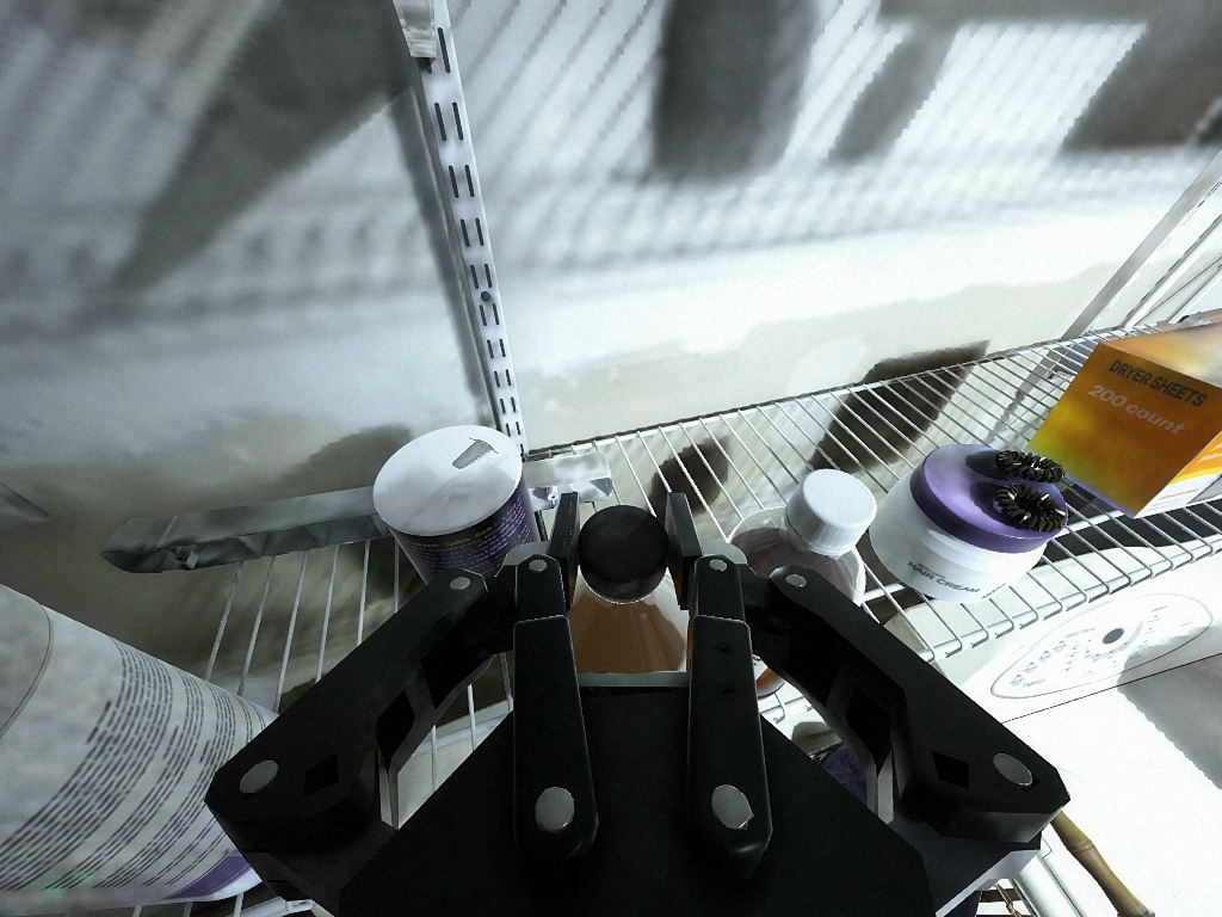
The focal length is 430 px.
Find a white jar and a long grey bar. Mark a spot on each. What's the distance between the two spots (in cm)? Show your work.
White jar: at (914, 547), depth ~ 33.1 cm
Long grey bar: at (189, 533), depth ~ 35.0 cm
Gap in the image plane ~ 57.4 cm
Depth gap = 35.0 - 33.1 = 1.9 cm
Total distance = sqrt(gap in the image plane**2 + depth gap**2) = sqrt(57.4**2 + 1.9**2) = 57.4 cm
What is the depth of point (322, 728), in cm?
7.5
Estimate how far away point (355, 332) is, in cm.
34.5
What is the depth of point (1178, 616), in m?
0.561
